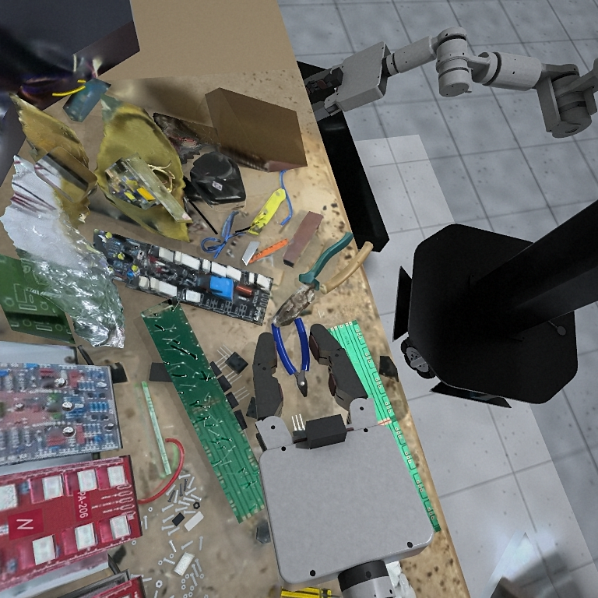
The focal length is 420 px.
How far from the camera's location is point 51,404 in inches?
19.68

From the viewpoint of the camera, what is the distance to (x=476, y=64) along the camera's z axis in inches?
37.39

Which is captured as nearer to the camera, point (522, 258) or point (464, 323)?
point (522, 258)

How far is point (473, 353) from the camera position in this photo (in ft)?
3.870

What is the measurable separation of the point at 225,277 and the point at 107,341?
0.179 meters

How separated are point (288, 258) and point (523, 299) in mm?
669

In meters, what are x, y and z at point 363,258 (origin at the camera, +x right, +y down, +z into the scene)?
(0.100, -0.064, 0.652)

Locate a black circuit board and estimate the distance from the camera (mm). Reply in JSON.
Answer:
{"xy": [153, 267], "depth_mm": 597}

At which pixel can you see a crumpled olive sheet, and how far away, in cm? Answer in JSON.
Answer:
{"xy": [130, 129], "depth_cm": 61.4}

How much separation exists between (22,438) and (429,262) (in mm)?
1090

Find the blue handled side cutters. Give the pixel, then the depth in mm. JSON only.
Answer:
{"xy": [300, 383], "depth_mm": 580}

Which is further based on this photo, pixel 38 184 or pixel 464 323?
pixel 464 323

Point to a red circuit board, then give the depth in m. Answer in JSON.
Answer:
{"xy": [97, 494], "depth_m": 0.476}

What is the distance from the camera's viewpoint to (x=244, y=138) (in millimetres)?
636

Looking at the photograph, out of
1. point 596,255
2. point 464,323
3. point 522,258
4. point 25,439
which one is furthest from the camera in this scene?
point 464,323

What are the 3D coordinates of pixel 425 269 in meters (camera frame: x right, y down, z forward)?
(0.379, -0.087, 1.248)

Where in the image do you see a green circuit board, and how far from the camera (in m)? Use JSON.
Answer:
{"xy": [170, 330], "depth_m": 0.560}

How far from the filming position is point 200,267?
61.6 cm

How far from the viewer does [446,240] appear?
1.296m

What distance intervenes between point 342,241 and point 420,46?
0.629 m

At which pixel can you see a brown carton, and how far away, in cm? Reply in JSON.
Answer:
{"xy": [275, 149], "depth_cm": 62.8}

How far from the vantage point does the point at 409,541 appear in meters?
0.397

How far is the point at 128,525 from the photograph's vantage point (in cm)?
46.8
